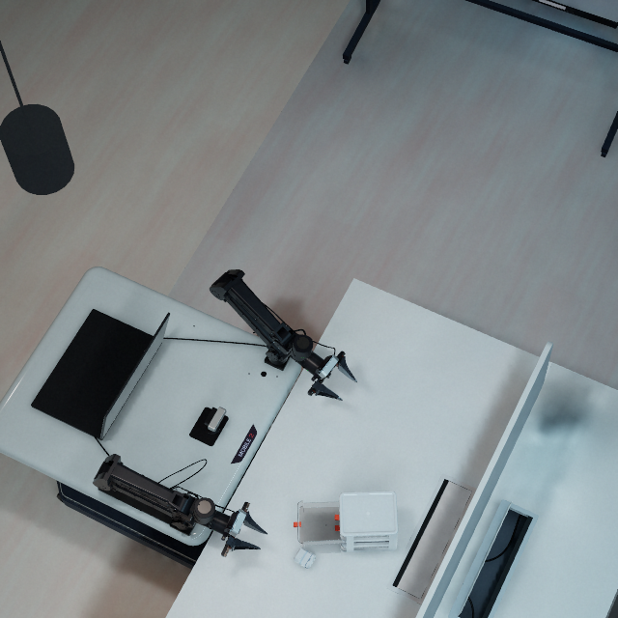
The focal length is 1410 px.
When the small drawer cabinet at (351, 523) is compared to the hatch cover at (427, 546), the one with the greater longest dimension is the hatch cover.
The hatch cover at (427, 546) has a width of 0.08 m.
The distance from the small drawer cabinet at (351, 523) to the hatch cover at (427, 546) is 0.27 m.
